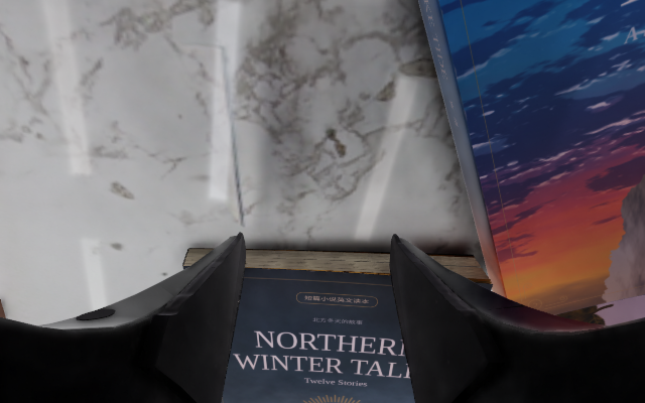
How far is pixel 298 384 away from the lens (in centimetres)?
21.6

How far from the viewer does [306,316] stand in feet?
0.614

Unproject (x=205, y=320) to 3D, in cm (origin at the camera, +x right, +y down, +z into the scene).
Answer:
(-3.2, 3.2, 9.8)

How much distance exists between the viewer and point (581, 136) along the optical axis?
0.130 meters

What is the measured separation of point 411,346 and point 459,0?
4.31 inches

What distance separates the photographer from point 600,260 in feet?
0.517

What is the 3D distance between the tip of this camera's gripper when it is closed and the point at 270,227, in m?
0.044

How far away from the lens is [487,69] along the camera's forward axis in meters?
0.119

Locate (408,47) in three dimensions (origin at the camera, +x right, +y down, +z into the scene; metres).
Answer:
(0.033, -0.059, 0.140)

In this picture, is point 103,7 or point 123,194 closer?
point 103,7

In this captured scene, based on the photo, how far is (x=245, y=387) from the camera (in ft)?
0.717

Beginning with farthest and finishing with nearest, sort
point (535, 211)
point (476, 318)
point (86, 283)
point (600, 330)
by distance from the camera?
point (86, 283) > point (535, 211) > point (476, 318) > point (600, 330)

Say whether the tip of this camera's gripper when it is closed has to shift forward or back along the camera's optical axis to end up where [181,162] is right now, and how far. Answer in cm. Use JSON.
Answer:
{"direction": "forward", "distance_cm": 1.9}

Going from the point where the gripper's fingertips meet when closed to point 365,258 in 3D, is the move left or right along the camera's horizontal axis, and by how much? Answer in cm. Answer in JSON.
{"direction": "right", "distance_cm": 2.3}

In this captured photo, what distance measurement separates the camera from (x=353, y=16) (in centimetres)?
13.4

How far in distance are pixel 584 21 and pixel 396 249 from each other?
0.309ft

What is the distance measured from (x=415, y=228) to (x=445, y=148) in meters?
0.043

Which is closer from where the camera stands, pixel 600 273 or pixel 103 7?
pixel 103 7

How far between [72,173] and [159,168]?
4.0 cm

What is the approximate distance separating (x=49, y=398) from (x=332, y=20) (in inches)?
5.25

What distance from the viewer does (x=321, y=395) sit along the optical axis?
22.0 centimetres

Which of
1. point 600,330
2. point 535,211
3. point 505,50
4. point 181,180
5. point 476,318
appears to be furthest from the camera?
point 181,180

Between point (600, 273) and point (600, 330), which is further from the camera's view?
point (600, 273)

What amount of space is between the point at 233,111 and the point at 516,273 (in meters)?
0.142

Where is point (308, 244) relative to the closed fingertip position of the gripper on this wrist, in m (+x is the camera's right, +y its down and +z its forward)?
(-0.005, 0.009, 0.042)

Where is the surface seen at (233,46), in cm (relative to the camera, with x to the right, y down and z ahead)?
(-3.4, -5.9, 13.9)

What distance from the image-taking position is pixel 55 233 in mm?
181
